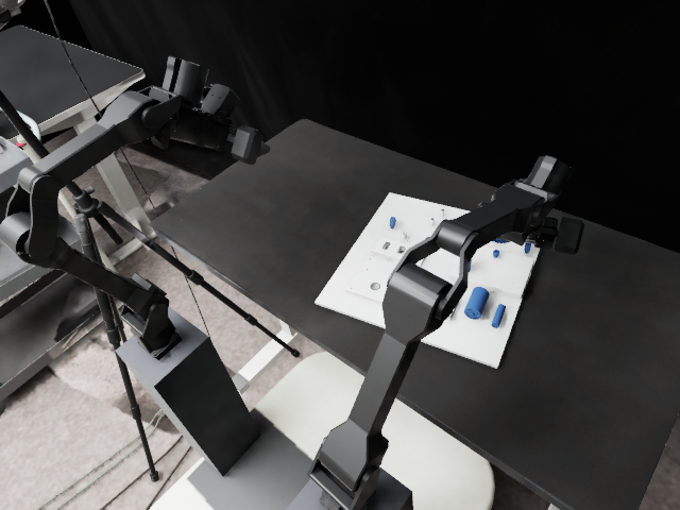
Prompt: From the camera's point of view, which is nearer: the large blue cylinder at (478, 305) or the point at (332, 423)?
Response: the large blue cylinder at (478, 305)

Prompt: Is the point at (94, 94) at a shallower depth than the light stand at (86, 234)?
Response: no

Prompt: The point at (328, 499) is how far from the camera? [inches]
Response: 27.6 inches

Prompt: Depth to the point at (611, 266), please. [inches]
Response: 40.2 inches

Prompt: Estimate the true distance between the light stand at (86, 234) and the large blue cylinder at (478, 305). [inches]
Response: 37.4 inches

